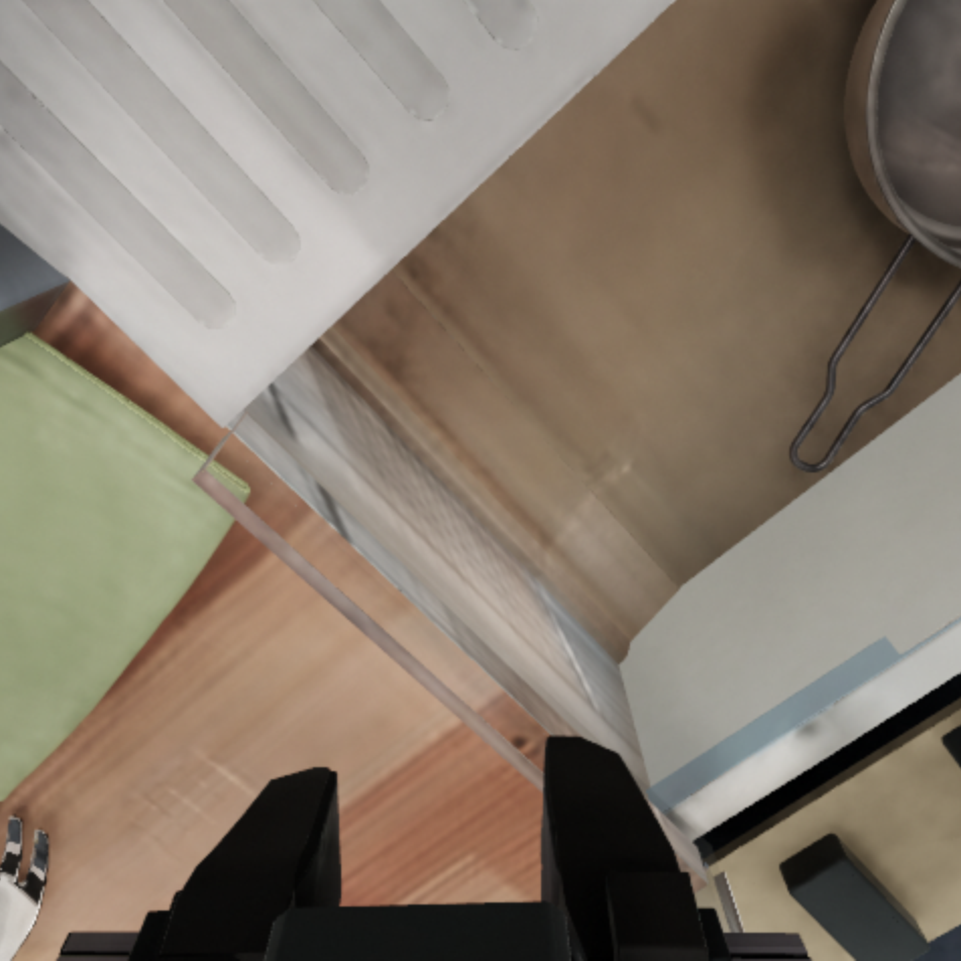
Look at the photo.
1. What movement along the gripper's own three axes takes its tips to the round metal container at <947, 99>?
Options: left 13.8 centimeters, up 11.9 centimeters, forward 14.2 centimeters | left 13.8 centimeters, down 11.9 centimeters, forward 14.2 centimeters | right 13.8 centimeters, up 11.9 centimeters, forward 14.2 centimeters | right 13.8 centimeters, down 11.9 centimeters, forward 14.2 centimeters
right 13.8 centimeters, up 11.9 centimeters, forward 14.2 centimeters
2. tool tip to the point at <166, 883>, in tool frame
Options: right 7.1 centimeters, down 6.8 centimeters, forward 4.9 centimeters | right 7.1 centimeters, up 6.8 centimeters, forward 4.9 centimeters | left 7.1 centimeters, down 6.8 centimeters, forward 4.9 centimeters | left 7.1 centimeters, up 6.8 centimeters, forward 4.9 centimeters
left 7.1 centimeters, down 6.8 centimeters, forward 4.9 centimeters
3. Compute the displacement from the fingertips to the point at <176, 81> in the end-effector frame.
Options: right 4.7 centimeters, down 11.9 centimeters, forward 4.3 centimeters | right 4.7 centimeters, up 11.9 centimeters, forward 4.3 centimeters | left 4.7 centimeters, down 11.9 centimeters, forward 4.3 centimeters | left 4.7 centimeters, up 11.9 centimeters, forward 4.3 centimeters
left 4.7 centimeters, up 11.9 centimeters, forward 4.3 centimeters
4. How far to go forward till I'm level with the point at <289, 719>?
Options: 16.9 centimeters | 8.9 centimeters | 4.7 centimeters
4.7 centimeters
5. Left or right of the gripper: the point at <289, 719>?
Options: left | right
left
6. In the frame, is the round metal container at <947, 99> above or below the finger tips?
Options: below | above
above
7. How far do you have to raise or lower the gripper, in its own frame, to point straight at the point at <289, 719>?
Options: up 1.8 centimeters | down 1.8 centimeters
down 1.8 centimeters
